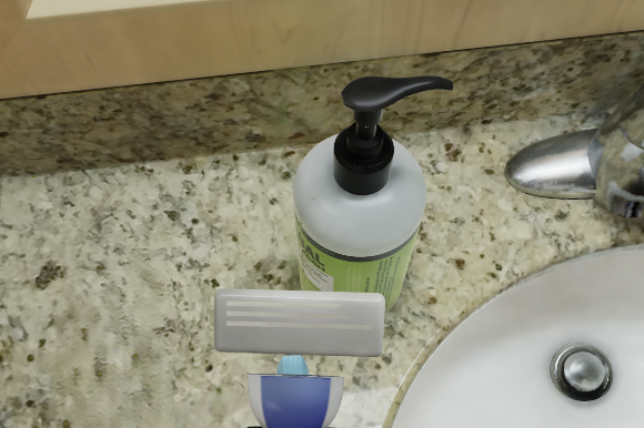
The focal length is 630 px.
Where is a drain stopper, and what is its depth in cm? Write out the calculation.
Position in the image: (589, 366)
Opposite edges: (562, 371), (604, 371)
Size in pixels = 604 - 562 = 42 px
Real size ~ 3.5 cm
Depth = focal length * real size / size in pixels = 630 * 3.5 / 42 = 52.5 cm
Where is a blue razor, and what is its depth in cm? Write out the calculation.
Position in the image: (332, 323)
Opposite edges: (214, 319), (384, 325)
Size in pixels = sqrt((384 - 214)**2 + (325 - 319)**2) = 170 px
Real size ~ 3.8 cm
Depth = focal length * real size / size in pixels = 630 * 3.8 / 170 = 14.1 cm
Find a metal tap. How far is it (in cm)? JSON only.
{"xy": [541, 169], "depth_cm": 43.0}
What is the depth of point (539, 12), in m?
0.36
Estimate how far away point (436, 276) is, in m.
0.42
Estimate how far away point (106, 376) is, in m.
0.39
